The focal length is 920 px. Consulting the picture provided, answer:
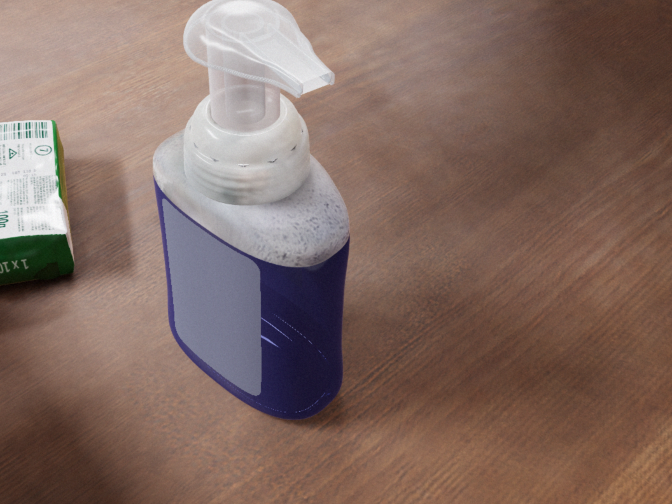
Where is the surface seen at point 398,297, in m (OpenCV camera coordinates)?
(0.029, 0.021, 0.426)

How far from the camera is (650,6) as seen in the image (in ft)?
2.025

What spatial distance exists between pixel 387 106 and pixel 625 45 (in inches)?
6.72

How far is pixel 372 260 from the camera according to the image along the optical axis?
441 millimetres

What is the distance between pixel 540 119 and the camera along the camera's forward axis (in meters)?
0.525

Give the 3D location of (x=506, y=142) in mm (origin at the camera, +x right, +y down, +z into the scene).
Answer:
(95, -61, 509)

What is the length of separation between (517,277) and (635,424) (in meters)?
0.090

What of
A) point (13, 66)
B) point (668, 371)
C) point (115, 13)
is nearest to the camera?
point (668, 371)

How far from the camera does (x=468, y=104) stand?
53.2 centimetres

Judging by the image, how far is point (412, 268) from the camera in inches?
17.27

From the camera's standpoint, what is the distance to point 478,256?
0.446 m

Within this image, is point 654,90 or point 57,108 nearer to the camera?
point 57,108

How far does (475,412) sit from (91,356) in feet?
0.537

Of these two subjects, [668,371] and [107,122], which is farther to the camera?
[107,122]

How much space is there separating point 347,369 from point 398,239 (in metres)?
0.084

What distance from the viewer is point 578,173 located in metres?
0.493

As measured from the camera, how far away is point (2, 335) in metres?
0.401

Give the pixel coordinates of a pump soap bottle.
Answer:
(257, 324)
